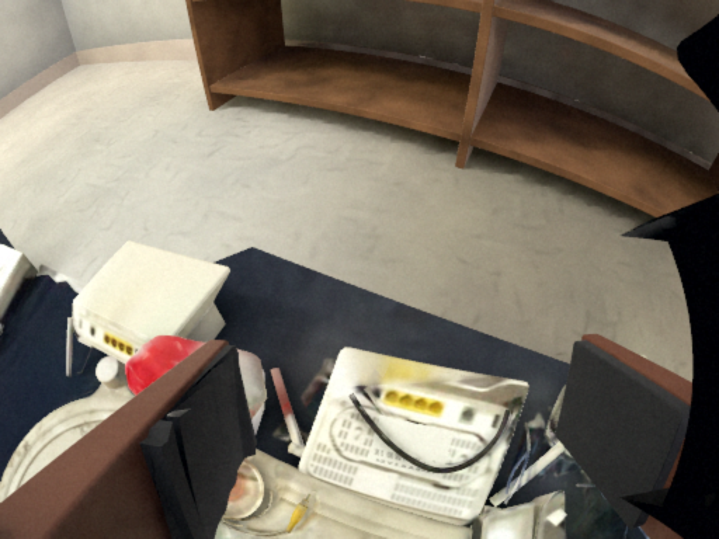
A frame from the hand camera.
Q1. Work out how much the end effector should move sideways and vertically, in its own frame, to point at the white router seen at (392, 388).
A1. right 23 mm; down 142 mm

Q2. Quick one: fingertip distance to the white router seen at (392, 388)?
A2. 317 mm

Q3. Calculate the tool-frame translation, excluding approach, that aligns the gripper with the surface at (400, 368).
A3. right 32 mm; down 124 mm

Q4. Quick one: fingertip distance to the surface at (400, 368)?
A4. 320 mm

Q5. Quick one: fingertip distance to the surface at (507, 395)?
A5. 340 mm

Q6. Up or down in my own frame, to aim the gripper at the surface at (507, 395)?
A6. down

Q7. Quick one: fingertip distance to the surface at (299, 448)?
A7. 347 mm

